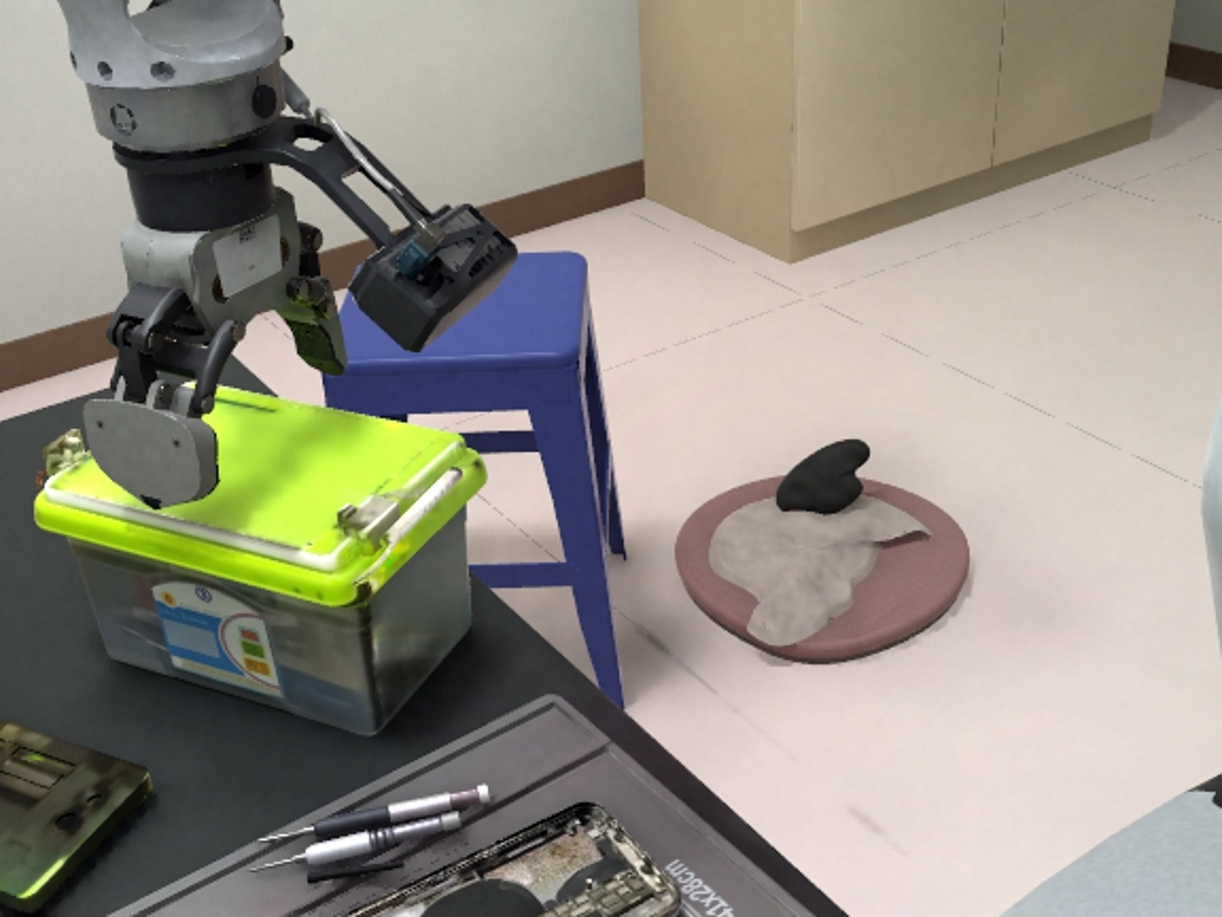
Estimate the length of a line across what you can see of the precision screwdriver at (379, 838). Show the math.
Real span ≈ 8.7 cm
Edges: (248, 871), (460, 818)
Span in the image = √((460 - 248)² + (871 - 818)²) = 219 px
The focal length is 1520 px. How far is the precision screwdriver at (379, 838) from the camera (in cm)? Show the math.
Distance = focal length × real span / span in the image = 1520 × 8.7 / 219 = 60.4 cm
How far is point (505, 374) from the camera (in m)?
1.56
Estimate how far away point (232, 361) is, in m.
1.02
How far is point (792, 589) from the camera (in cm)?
184.7
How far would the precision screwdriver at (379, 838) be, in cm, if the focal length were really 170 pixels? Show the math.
Distance = focal length × real span / span in the image = 170 × 8.7 / 219 = 6.8 cm
